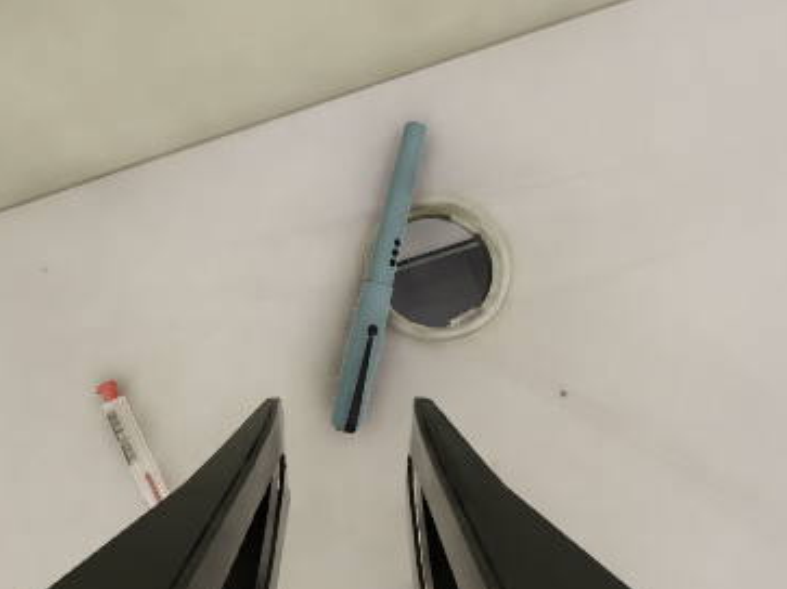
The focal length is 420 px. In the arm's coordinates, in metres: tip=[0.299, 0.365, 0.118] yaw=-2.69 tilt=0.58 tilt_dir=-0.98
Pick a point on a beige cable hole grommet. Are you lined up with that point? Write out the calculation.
Beige cable hole grommet: at (465, 211)
Going straight down, the gripper lands at: (365, 378)
Error right in the image ≈ 0.047 m
Error up in the image ≈ 0.075 m
Image right, in the arm's axes = (cos(yaw), sin(yaw)) = (cos(-2.69), sin(-2.69)) = (-0.900, -0.436)
Image up, in the arm's axes = (-sin(yaw), cos(yaw)) = (0.436, -0.900)
Move = error right × image right + error up × image up = 0.047 × (-0.900, -0.436) + 0.075 × (0.436, -0.900) = (-0.010, -0.088) m
Goal = tip + move = (0.299, 0.365) + (-0.010, -0.088) = (0.289, 0.277) m
Length of the move = √((-0.010)² + (-0.088)²) = 0.089 m
Lined up (within 0.02 m)? 0.089 ≥ 0.02, so no
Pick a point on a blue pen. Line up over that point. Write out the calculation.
Blue pen: at (415, 135)
Going straight down, the gripper lands at: (365, 378)
Error right in the image ≈ 0.024 m
Error up in the image ≈ 0.109 m
Image right, in the arm's axes = (cos(yaw), sin(yaw)) = (cos(-2.69), sin(-2.69)) = (-0.900, -0.436)
Image up, in the arm's axes = (-sin(yaw), cos(yaw)) = (0.436, -0.900)
Move = error right × image right + error up × image up = 0.024 × (-0.900, -0.436) + 0.109 × (0.436, -0.900) = (0.026, -0.109) m
Goal = tip + move = (0.299, 0.365) + (0.026, -0.109) = (0.325, 0.256) m
Length of the move = √(0.026² + (-0.109)²) = 0.112 m
Lined up to begin with (within 0.02 m)? 0.112 ≥ 0.02, so no
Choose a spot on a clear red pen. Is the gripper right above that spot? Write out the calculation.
Clear red pen: at (148, 477)
Going straight down, the gripper lands at: (365, 378)
Error right in the image ≈ -0.098 m
Error up in the image ≈ -0.045 m
Image right, in the arm's axes = (cos(yaw), sin(yaw)) = (cos(-2.69), sin(-2.69)) = (-0.900, -0.436)
Image up, in the arm's axes = (-sin(yaw), cos(yaw)) = (0.436, -0.900)
Move = error right × image right + error up × image up = -0.098 × (-0.900, -0.436) + (-0.045) × (0.436, -0.900) = (0.069, 0.083) m
Goal = tip + move = (0.299, 0.365) + (0.069, 0.083) = (0.368, 0.448) m
Length of the move = √(0.069² + 0.083²) = 0.108 m
Lined up (within 0.02 m)? 0.108 ≥ 0.02, so no
